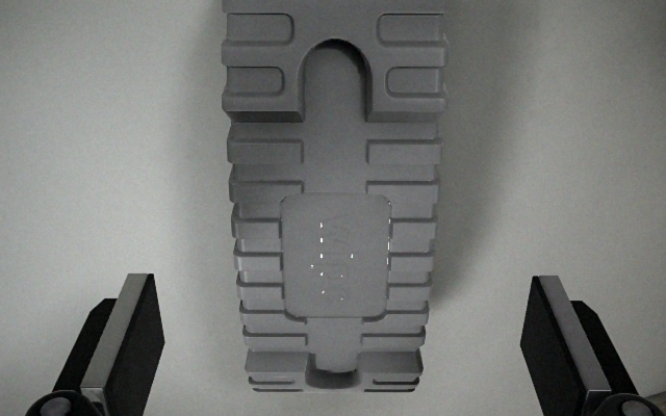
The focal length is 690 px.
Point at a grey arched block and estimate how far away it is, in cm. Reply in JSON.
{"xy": [343, 68], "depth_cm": 16.6}
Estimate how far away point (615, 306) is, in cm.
25.5
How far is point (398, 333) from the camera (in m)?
0.199
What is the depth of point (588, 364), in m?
0.136
